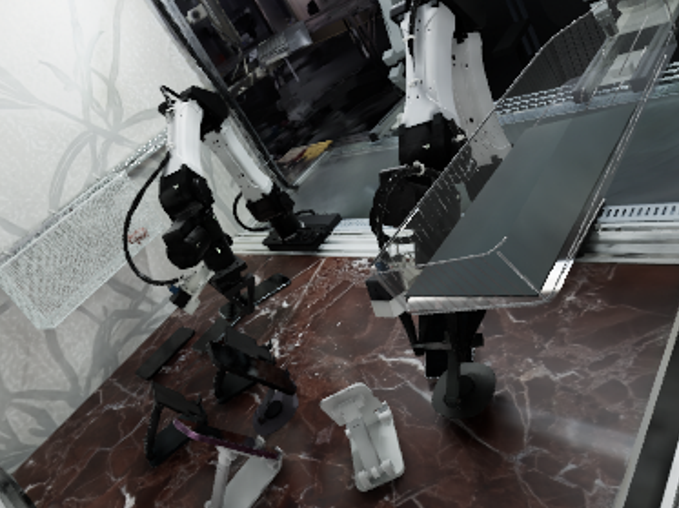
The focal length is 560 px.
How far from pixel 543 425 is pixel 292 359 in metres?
0.466

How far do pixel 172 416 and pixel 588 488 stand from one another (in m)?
0.735

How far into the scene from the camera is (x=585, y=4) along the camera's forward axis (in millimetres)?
2064

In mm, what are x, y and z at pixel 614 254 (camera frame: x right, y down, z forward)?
(393, -3, 837)

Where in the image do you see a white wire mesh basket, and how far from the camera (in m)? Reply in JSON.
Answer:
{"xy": [13, 297], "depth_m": 1.198}

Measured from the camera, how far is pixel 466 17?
77.4cm

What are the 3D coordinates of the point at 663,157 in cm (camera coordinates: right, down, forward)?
(53.9, -16.4, 96.1)

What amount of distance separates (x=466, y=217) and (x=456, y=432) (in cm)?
36.7

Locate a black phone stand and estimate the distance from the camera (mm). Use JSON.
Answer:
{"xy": [153, 448], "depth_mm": 1001}

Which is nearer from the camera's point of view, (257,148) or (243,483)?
(243,483)

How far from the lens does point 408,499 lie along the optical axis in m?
0.694

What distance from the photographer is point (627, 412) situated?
2.115 ft

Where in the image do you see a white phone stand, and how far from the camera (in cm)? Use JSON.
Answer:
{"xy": [375, 428], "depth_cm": 79.1}

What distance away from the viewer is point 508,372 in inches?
30.10

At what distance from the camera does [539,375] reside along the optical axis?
736 millimetres

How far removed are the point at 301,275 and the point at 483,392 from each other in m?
0.603

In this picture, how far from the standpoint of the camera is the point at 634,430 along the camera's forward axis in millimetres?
626

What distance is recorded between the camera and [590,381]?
69.5 centimetres

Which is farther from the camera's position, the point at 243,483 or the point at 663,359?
the point at 243,483

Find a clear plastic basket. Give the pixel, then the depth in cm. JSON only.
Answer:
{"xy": [577, 81], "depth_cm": 56.3}

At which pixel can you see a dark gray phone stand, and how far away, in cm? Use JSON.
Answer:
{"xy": [465, 388], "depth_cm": 72.9}

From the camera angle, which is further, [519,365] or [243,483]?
[243,483]
